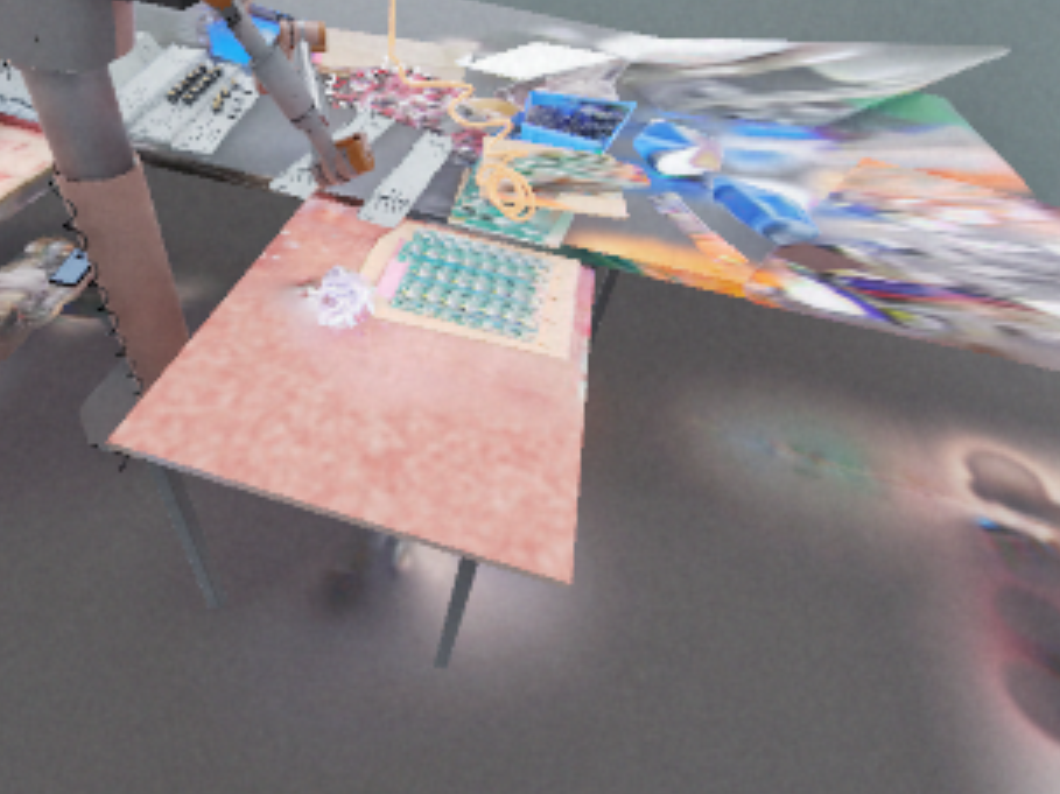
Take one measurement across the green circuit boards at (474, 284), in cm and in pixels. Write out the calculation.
Real size: about 33.9 cm
Endpoints: (402, 266), (545, 303)
Size in the image = sqrt((545 - 402)^2 + (303 - 266)^2) = 148 px
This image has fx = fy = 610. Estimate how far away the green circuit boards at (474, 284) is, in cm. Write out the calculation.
Distance from the camera = focal length * real size / size in the image = 610 * 33.9 / 148 = 139.7 cm
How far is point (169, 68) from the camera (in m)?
1.82
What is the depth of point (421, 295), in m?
1.33
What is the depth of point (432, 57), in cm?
211.9
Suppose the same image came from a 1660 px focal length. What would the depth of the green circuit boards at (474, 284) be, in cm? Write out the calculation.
Distance from the camera = focal length * real size / size in the image = 1660 * 33.9 / 148 = 380.2 cm
